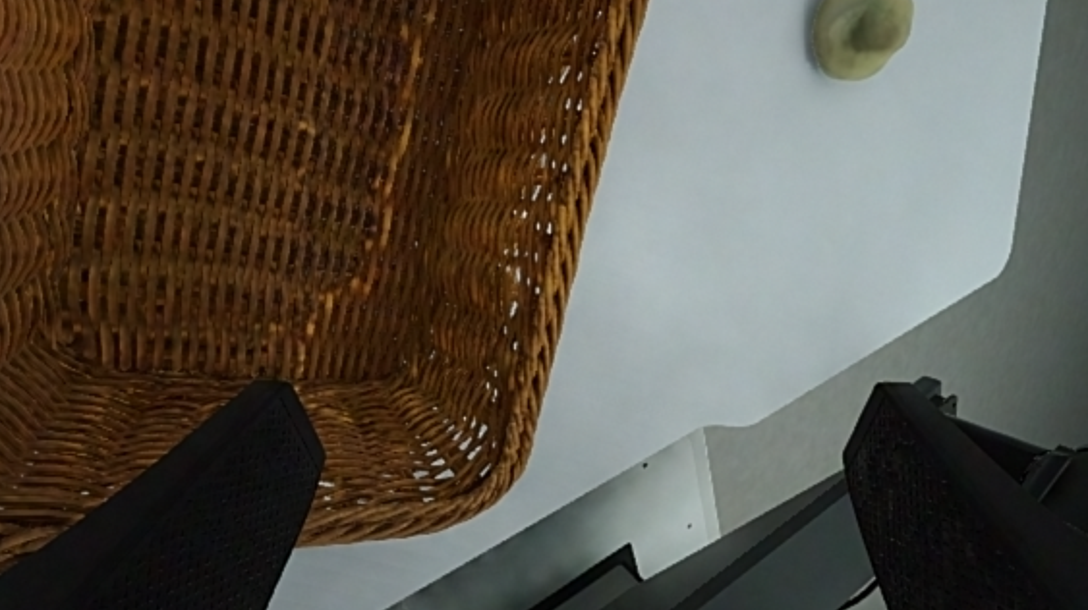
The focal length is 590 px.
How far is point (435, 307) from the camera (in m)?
0.28
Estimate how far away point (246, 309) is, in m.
0.24
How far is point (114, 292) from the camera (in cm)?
21.3
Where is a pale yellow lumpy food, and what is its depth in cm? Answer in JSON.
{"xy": [866, 29], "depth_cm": 36.6}
